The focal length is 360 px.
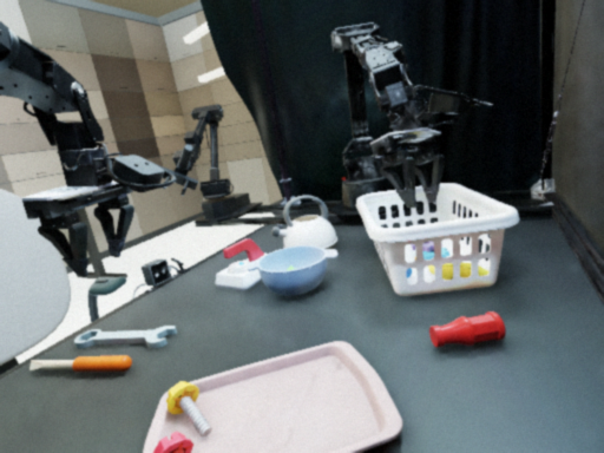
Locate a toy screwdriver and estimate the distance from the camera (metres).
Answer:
(122, 365), 0.453 metres

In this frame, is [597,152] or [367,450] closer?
[367,450]

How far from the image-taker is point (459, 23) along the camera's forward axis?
888 mm

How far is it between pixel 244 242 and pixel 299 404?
37.9 cm

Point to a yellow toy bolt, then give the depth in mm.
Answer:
[181,402], 357 mm

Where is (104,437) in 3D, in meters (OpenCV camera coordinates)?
(-0.198, 0.211, 0.358)

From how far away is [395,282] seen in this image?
1.720 feet

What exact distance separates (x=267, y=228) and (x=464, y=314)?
2.218 feet

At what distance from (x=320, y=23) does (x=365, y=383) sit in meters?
1.013

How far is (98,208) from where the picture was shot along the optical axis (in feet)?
1.734

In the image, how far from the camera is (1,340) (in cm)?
99.2

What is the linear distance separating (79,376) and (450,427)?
1.468 ft

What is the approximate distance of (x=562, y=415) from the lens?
299mm

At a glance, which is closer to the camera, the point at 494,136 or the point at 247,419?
the point at 247,419

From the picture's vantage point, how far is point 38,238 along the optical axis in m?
1.108

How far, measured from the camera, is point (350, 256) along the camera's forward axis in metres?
0.728

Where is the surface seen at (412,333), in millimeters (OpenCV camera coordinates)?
(137, 132, 443)

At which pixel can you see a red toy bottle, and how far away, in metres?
(470, 328), 0.390 metres

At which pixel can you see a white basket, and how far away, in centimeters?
(496, 222), 46.1 centimeters

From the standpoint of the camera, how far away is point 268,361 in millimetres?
412

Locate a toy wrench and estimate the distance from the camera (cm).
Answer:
(110, 337), 53.3 cm

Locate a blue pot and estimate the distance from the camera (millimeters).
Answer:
(312, 277), 572 millimeters

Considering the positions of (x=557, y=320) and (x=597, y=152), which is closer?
(x=557, y=320)
